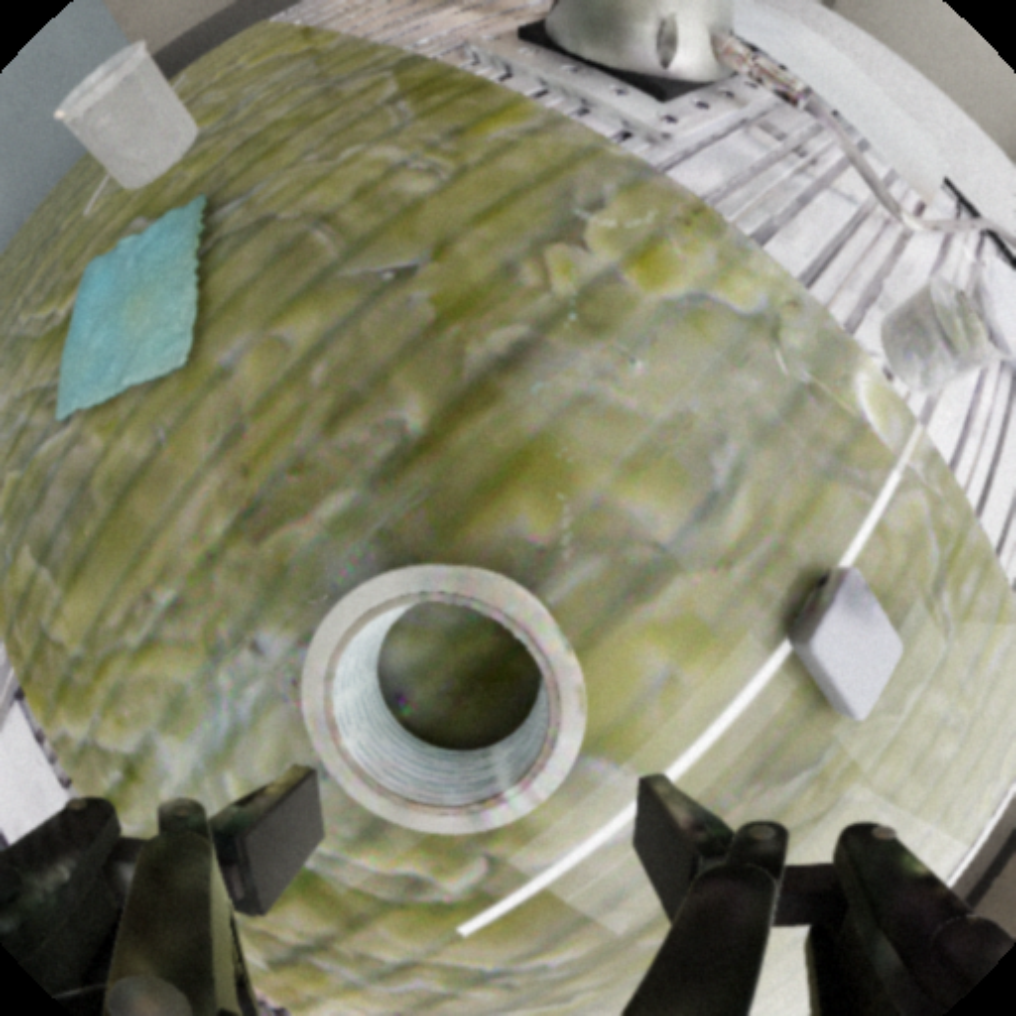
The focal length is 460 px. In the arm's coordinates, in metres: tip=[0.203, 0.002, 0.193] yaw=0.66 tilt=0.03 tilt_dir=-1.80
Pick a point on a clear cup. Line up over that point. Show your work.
Clear cup: pixel (957, 326)
Spot straight below the gripper: (495, 697)
Error right in the picture ≈ 0.244 m
Error up in the picture ≈ 0.173 m
Picture right, in the arm's axes = (cos(yaw), sin(yaw)) = (cos(0.66), sin(0.66)) = (0.790, 0.613)
Picture up, in the arm's axes = (-sin(yaw), cos(yaw)) = (-0.613, 0.790)
Move = error right × picture right + error up × picture up = 0.244 × (0.790, 0.613) + 0.173 × (-0.613, 0.790) = (0.087, 0.286) m
Goal = tip + move = (0.203, 0.002) + (0.087, 0.286) = (0.290, 0.288) m
Length of the move = √(0.087² + 0.286²) = 0.299 m
Lined up before the move (within 0.02 m)? 0.299 ≥ 0.02, so no
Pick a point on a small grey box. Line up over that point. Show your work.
Small grey box: pixel (858, 651)
Spot straight below the gripper: (495, 697)
Error right in the picture ≈ 0.175 m
Error up in the picture ≈ 0.012 m
Picture right, in the arm's axes = (cos(yaw), sin(yaw)) = (cos(0.66), sin(0.66)) = (0.790, 0.613)
Picture up, in the arm's axes = (-sin(yaw), cos(yaw)) = (-0.613, 0.790)
Move = error right × picture right + error up × picture up = 0.175 × (0.790, 0.613) + 0.012 × (-0.613, 0.790) = (0.131, 0.117) m
Goal = tip + move = (0.203, 0.002) + (0.131, 0.117) = (0.334, 0.119) m
Length of the move = √(0.131² + 0.117²) = 0.176 m
Lined up before the move (within 0.02 m)? 0.176 ≥ 0.02, so no
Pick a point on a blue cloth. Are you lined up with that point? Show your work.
Blue cloth: pixel (118, 338)
Spot straight below the gripper: (495, 697)
Error right in the picture ≈ -0.261 m
Error up in the picture ≈ 0.204 m
Picture right, in the arm's axes = (cos(yaw), sin(yaw)) = (cos(0.66), sin(0.66)) = (0.790, 0.613)
Picture up, in the arm's axes = (-sin(yaw), cos(yaw)) = (-0.613, 0.790)
Move = error right × picture right + error up × picture up = -0.261 × (0.790, 0.613) + 0.204 × (-0.613, 0.790) = (-0.331, 0.001) m
Goal = tip + move = (0.203, 0.002) + (-0.331, 0.001) = (-0.128, 0.003) m
Length of the move = √((-0.331)² + 0.001²) = 0.331 m
Lined up (within 0.02 m)? 0.331 ≥ 0.02, so no
